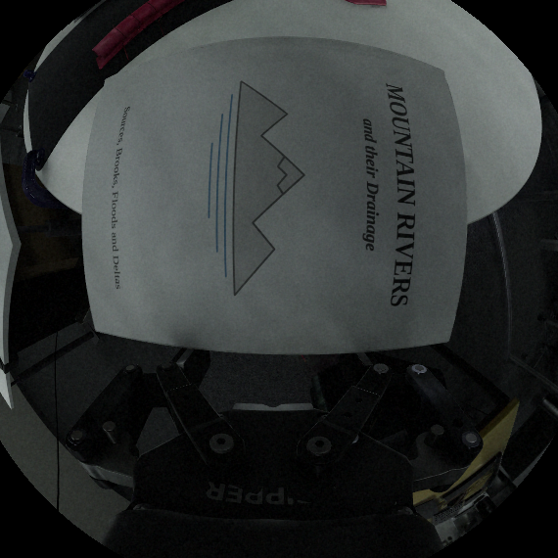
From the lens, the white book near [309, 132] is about 88 millimetres away.
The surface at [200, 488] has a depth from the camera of 36 millimetres.
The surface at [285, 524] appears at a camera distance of 17 millimetres.
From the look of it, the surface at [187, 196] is 95 millimetres from the camera.
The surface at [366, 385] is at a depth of 80 millimetres.
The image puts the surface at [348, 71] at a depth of 78 millimetres.
